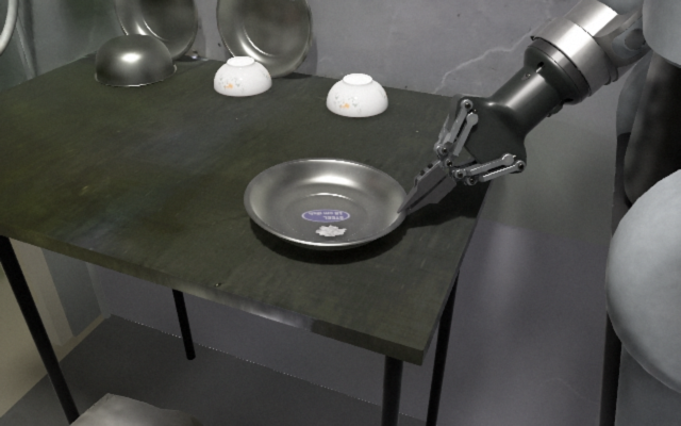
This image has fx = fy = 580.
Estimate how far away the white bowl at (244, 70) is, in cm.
83.9
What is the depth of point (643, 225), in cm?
27.6
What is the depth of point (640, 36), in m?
0.47
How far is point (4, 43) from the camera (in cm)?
102.9
